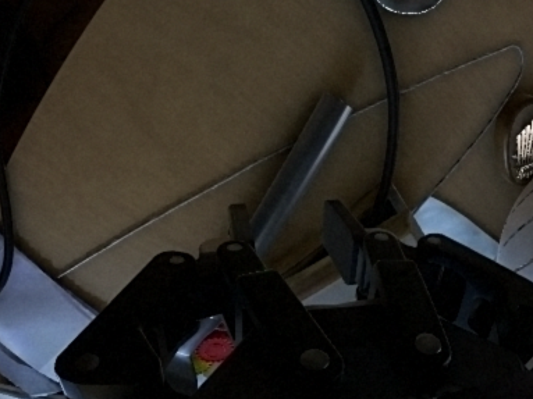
Operator: Which direction and how far sideways to align the fingertips with the white paper seen at (31, 331)? Use a full sentence.
Robot: The off-center distance of the white paper seen at (31, 331) from the gripper centerline is 17.4cm left.
Operator: What lateral correction lines the TCP up with the black spatula seen at (313, 134)? Use a full sentence.
Robot: The lateral move that lines the hand up with the black spatula seen at (313, 134) is 2.6cm right.
Operator: To get my fingers lined up with point (529, 81), which way and how far do I move sideways? Use a full sentence.
Robot: The sideways correction needed to align the end effector with point (529, 81) is 20.7cm right.
Operator: How far does the TCP still need to travel forward to reach the level of point (529, 81)? Use a full sentence.
Robot: The gripper's remaining advance to be level with point (529, 81) is 7.6cm.
Operator: Give the two-axis move, ignoring depth, that centers the gripper on point (148, 32). Use a full sentence.
Robot: Lining the jaws up with point (148, 32) requires a translation of 6.5cm left and 8.3cm up.
Operator: From the camera's perspective on the wrist, up or down to point at the white paper seen at (31, 331)? Use a full sentence.
Robot: As shown by the wrist cam, the gripper reaches the white paper seen at (31, 331) in aim by moving down.
